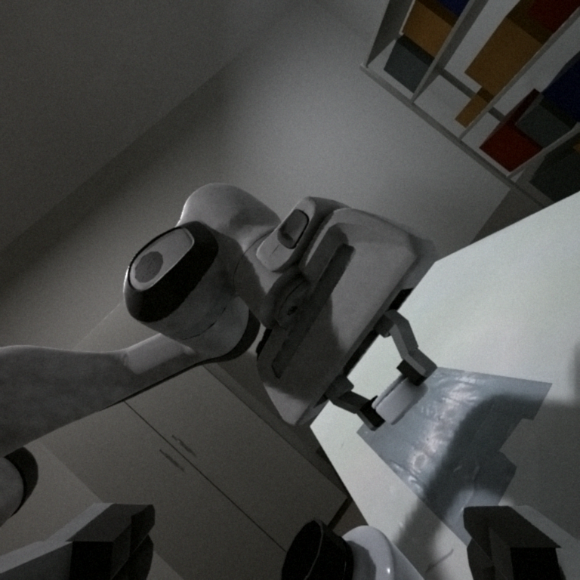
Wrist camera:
Is the surface at [275, 386] left or right of the robot hand?
Left
Is the surface at [301, 325] positioned less than 10 centimetres from the arm's fingertips?
No
Robot, how far forward along the gripper's pointing direction is the surface at [275, 386] from your fingertips (cm)?
20.2 centimetres
How would the gripper need to translate, in its own coordinates, for its tips to touch the surface at [422, 376] (cm)?
Right 7.7 centimetres / up 2.6 centimetres / forward 11.6 centimetres
How big a vertical shift, in the gripper frame, aims the gripper at the surface at [275, 386] (cm)?
Up 0.6 centimetres
